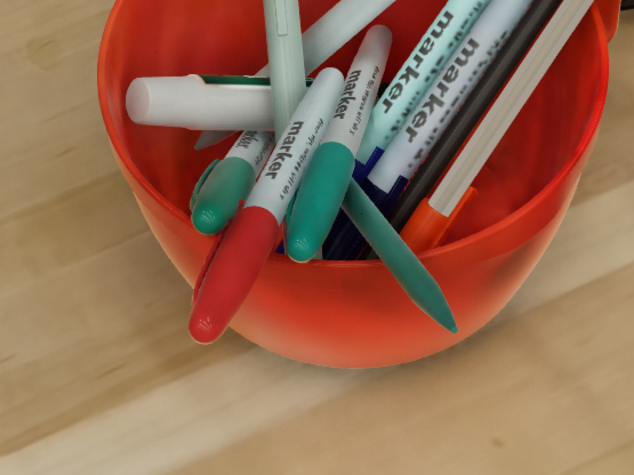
The distance from the thick marker at x=207, y=93 to the dark green writing utensil at x=395, y=259 is 10 centimetres.
The distance from the camera to the spot at pixel x=9, y=118 is 72 centimetres.
The distance between the camera and the thick marker at x=207, y=93 comes out to 64 centimetres.
The distance between the lens and the dark green writing utensil at x=395, y=259 is 56 centimetres.
The distance of the spot at pixel x=26, y=451 from the spot at pixel x=476, y=312 is about 13 centimetres.
Along the camera's viewing axis, the spot at pixel x=186, y=111 is 63 centimetres out.
Measured from the camera, the closer of the spot at pixel x=113, y=184 and the spot at pixel x=117, y=139 is the spot at pixel x=117, y=139.
Measured from the camera, the spot at pixel x=115, y=460 is 64 centimetres away.
